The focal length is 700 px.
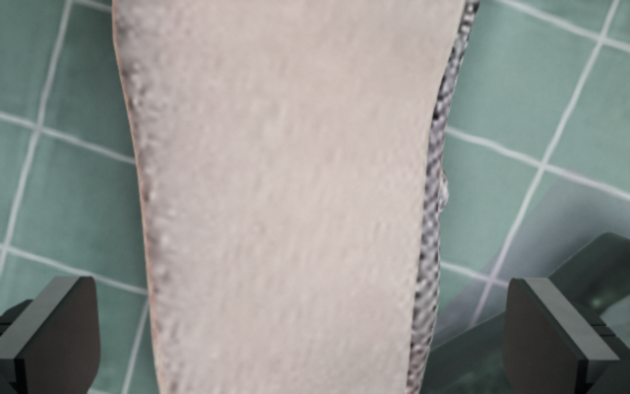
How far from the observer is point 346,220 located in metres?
0.17

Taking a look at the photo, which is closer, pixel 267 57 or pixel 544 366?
pixel 544 366

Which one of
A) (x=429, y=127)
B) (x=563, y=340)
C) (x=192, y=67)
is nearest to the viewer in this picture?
(x=563, y=340)

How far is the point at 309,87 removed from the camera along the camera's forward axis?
0.16 meters

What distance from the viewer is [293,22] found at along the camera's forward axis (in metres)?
0.16

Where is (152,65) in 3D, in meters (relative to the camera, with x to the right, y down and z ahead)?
(-0.036, -0.029, 0.154)

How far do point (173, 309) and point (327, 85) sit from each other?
64 millimetres

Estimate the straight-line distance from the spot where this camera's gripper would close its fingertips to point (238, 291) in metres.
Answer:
0.02

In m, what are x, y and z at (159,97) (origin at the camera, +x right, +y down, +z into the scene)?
(-0.034, -0.022, 0.155)

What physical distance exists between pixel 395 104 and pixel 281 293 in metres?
0.05

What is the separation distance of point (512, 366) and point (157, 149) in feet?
0.29

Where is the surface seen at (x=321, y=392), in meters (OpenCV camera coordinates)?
(0.002, 0.050, 0.178)

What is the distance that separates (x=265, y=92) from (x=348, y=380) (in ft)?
0.25

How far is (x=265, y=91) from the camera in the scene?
0.16 metres

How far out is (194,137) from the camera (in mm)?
157

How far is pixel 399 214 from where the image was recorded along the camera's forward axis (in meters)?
0.17

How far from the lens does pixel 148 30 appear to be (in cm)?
15.2

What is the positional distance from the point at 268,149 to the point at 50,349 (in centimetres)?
6.6

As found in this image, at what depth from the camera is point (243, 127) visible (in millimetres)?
158

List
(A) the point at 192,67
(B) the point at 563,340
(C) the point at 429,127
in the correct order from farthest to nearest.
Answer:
(C) the point at 429,127 > (A) the point at 192,67 > (B) the point at 563,340

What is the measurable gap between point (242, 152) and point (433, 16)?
0.06m

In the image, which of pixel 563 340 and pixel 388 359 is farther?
pixel 388 359

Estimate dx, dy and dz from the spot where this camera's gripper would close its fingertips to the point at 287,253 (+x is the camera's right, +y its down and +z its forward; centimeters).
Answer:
(-0.4, -1.1, 1.5)

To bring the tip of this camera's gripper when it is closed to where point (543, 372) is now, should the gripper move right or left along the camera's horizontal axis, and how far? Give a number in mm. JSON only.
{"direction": "right", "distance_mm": 43}

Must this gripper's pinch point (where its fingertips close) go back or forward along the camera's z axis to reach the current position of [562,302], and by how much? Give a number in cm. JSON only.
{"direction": "back", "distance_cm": 2.3}

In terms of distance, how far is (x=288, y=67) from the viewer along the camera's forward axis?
15.8 cm

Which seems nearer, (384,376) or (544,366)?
(544,366)
